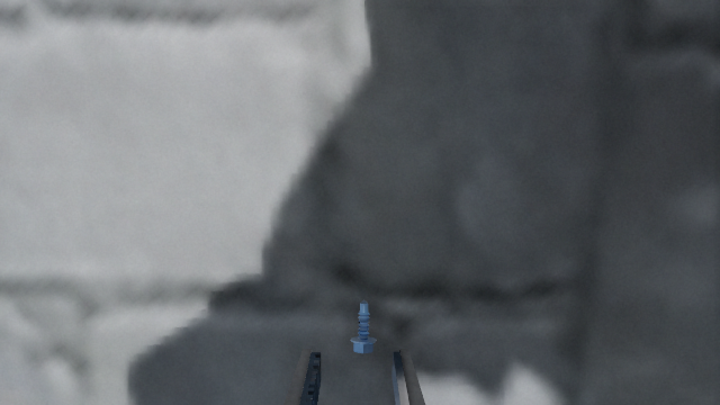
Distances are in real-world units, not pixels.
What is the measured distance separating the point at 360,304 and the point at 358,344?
0.016 metres

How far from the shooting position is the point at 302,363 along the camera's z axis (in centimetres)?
16.2

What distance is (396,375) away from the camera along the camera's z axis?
6.12 inches

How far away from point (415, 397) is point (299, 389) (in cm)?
3.9

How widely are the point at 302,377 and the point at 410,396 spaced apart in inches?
1.53

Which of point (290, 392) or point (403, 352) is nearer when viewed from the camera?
point (290, 392)

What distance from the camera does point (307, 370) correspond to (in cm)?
15.8

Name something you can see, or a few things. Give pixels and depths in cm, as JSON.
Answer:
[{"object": "blue screw", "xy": [360, 344], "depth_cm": 17.3}]

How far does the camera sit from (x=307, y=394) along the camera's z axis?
0.145m

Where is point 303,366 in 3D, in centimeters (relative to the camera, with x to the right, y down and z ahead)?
(-2.1, 6.1, 16.1)

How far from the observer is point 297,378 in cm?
15.3

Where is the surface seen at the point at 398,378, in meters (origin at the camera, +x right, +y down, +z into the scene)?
(0.014, 0.063, 0.153)

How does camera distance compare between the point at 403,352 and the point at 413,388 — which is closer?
the point at 413,388

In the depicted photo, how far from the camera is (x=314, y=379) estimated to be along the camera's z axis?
0.503 ft

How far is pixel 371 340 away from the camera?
0.175m

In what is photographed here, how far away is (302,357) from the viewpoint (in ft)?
0.548
